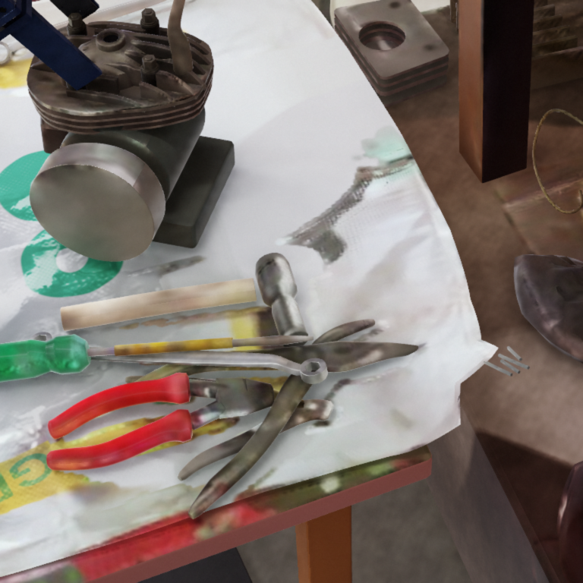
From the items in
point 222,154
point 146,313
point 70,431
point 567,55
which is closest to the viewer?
point 70,431

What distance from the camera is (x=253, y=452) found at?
3.365ft

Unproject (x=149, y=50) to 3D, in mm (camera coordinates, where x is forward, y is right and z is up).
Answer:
(1118, -116, 197)

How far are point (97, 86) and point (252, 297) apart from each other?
0.699ft

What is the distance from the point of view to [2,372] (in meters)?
1.076

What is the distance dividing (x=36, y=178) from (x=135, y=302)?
5.05 inches

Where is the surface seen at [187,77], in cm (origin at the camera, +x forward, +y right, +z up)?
(110.9, -8.4, 17.4)

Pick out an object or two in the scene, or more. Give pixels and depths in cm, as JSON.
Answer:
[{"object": "grey pliers", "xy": [228, 478], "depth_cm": 101.3}, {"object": "hammer", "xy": [215, 293], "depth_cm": 112.2}, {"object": "red handled pliers", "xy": [243, 395], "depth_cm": 105.6}, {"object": "grey engine block", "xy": [143, 96], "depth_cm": 110.3}, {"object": "silver ring spanner", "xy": [196, 360], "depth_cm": 107.2}, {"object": "green screwdriver", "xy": [16, 359], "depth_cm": 107.4}]

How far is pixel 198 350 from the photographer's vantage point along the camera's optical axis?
1084mm

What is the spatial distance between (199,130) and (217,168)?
37 millimetres

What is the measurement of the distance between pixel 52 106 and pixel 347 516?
414 millimetres

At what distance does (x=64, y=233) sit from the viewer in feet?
3.767

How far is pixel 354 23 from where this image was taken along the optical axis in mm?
1465

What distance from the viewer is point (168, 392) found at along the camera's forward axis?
3.451 feet

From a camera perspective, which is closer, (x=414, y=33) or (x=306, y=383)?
(x=306, y=383)

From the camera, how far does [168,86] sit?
1106mm

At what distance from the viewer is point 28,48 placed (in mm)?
1055

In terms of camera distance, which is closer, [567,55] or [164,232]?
[164,232]
